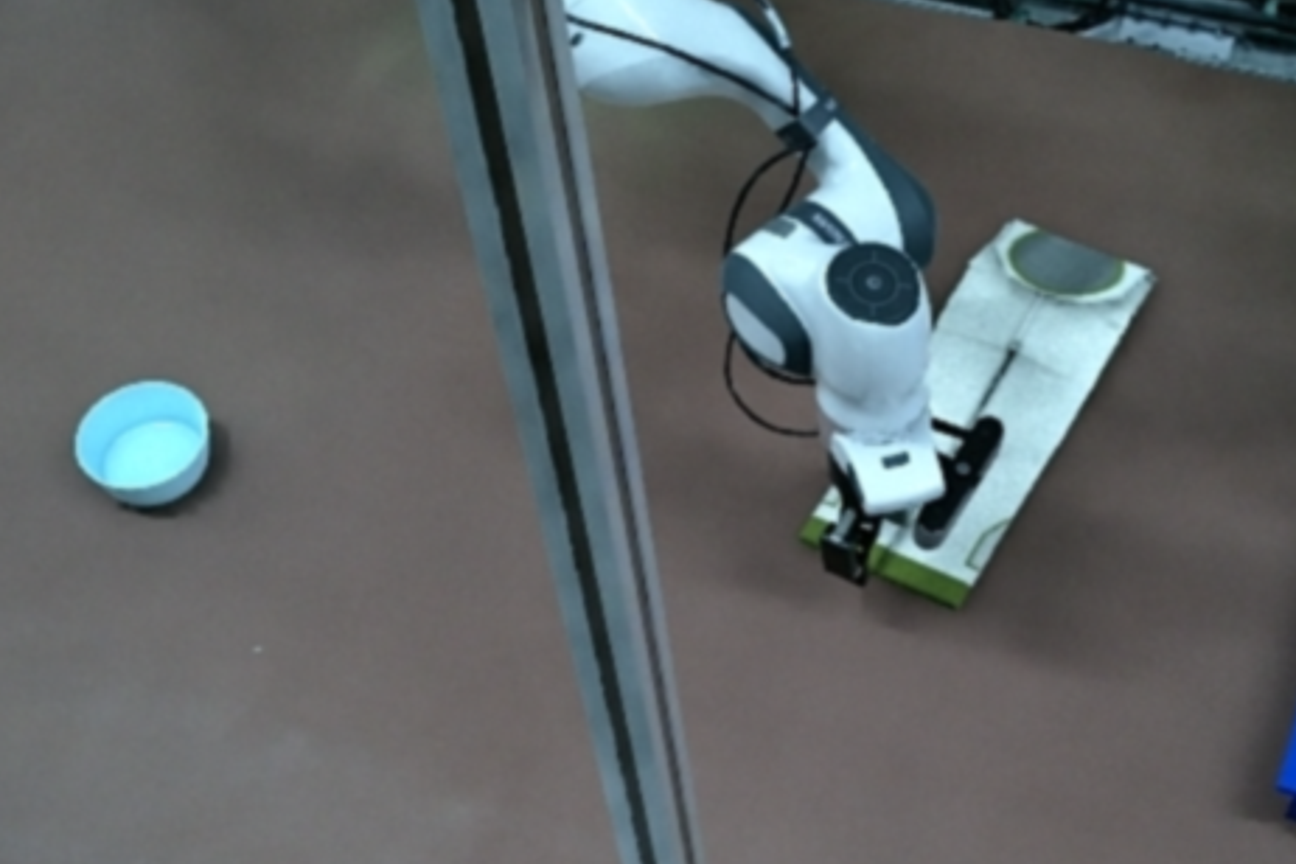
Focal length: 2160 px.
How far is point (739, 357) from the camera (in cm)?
202.1
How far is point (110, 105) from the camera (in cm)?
224.8
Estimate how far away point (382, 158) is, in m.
2.188
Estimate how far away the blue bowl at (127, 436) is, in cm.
191.5
